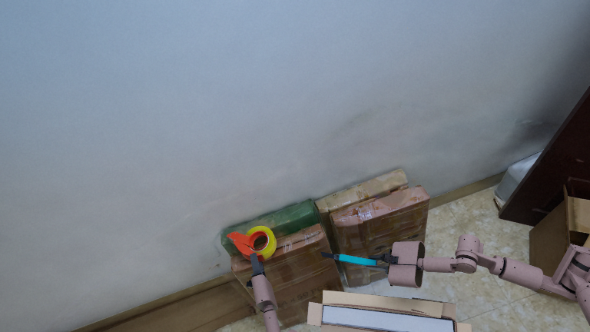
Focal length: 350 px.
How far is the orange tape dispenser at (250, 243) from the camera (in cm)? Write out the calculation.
Actual span ≈ 14.2 cm
Endpoints: (240, 252), (268, 228)
Span in pixels = √((268 - 240)² + (252 - 228)²) = 37 px
Depth = focal length × actual span / span in pixels = 350 × 14.2 / 37 = 134.3 cm
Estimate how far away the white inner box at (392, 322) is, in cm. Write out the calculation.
Actual span ≈ 43.9 cm
Endpoints: (322, 314), (453, 329)
Span in pixels = √((453 - 322)² + (329 - 314)²) = 132 px
Depth = focal length × actual span / span in pixels = 350 × 43.9 / 132 = 116.4 cm
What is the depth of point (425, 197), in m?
1.426
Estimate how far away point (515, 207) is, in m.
1.816
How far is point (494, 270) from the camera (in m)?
0.999
